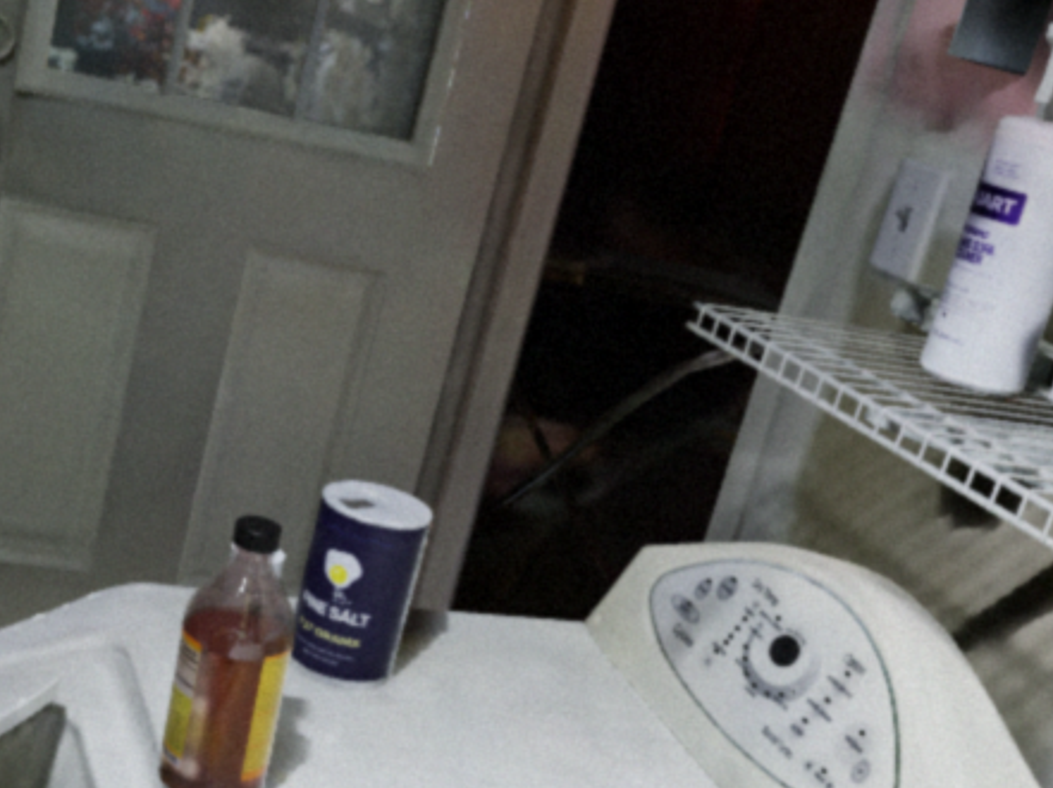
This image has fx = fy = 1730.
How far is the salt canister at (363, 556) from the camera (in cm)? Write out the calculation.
Real span ≈ 15.8 cm
Endpoints: (332, 685), (382, 484)
Apparent span = √((382 - 332)² + (685 - 484)²) = 207 px
Distance = focal length × real span / apparent span = 1730 × 15.8 / 207 = 132.0 cm
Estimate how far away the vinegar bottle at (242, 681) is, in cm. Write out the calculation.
Real span ≈ 7.0 cm
Endpoints: (174, 667), (283, 690)
Apparent span = √((283 - 174)² + (690 - 667)²) = 111 px
Distance = focal length × real span / apparent span = 1730 × 7.0 / 111 = 109.1 cm
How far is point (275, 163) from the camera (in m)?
2.483
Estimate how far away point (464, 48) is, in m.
2.478
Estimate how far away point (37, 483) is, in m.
2.587
